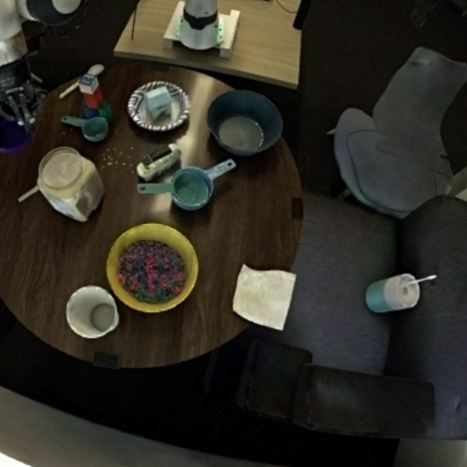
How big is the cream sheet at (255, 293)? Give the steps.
Actual size ≈ 12.2 cm
Opposite edges: (235, 289), (290, 302)
Apparent size = sqrt((290 - 235)^2 + (302 - 289)^2) = 57 px
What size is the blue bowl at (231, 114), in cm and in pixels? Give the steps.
Actual size ≈ 17.0 cm
Opposite edges: (218, 96), (269, 147)
Apparent size = sqrt((269 - 218)^2 + (147 - 96)^2) = 72 px
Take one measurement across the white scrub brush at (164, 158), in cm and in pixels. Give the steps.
Actual size ≈ 10.5 cm
Opposite edges: (137, 173), (180, 150)
Apparent size = sqrt((180 - 137)^2 + (173 - 150)^2) = 49 px
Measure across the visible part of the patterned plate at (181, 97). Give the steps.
Actual size ≈ 14.9 cm
Opposite edges: (128, 106), (190, 106)
Apparent size = 190 - 128 = 62 px
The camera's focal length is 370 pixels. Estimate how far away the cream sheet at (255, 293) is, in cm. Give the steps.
Depth = focal length * actual size / apparent size = 370 * 12.2 / 57 = 79.2 cm
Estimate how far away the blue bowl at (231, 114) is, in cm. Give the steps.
Depth = focal length * actual size / apparent size = 370 * 17.0 / 72 = 87.4 cm
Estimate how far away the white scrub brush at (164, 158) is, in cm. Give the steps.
Depth = focal length * actual size / apparent size = 370 * 10.5 / 49 = 79.3 cm
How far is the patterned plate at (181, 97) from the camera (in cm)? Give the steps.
Depth = focal length * actual size / apparent size = 370 * 14.9 / 62 = 88.9 cm
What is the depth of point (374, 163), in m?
1.62
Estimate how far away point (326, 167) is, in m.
2.10
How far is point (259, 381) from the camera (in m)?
1.13
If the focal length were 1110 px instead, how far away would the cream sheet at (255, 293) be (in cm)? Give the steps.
Depth = focal length * actual size / apparent size = 1110 * 12.2 / 57 = 237.6 cm
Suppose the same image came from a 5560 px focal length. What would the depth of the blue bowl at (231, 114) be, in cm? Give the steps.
Depth = focal length * actual size / apparent size = 5560 * 17.0 / 72 = 1312.8 cm
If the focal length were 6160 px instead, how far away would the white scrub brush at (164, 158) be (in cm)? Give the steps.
Depth = focal length * actual size / apparent size = 6160 * 10.5 / 49 = 1320.0 cm
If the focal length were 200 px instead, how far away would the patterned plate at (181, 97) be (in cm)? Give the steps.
Depth = focal length * actual size / apparent size = 200 * 14.9 / 62 = 48.1 cm
